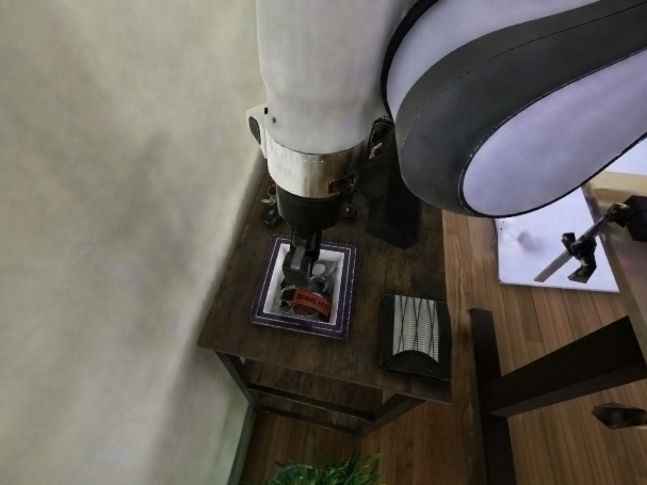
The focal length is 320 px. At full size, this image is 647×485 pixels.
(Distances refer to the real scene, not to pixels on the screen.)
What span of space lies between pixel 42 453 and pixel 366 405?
637mm

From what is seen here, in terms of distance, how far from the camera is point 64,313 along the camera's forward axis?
0.208 metres

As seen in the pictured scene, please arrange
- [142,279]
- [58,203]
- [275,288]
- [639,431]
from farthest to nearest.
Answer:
[639,431], [275,288], [142,279], [58,203]

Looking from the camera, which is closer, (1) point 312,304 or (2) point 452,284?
(1) point 312,304

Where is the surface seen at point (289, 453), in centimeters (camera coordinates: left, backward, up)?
(13.2, -99.8, -68.5)

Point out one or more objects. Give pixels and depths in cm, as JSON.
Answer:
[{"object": "square tray", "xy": [293, 322], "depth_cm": 45.4}]

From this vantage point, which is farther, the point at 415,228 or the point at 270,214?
the point at 270,214

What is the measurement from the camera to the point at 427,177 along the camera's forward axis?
17.4 cm

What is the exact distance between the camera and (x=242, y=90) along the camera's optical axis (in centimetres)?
50.6

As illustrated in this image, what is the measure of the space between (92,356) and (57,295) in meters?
0.075

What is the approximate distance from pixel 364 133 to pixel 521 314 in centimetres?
139.3

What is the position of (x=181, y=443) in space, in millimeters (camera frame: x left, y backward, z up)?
(235, -467, -323)

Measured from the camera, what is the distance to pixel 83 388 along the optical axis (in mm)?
237

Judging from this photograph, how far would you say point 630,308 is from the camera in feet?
2.025

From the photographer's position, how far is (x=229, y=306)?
485 mm

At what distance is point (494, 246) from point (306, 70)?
1.581 metres

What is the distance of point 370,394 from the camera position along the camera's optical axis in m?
0.742

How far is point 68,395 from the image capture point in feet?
0.728
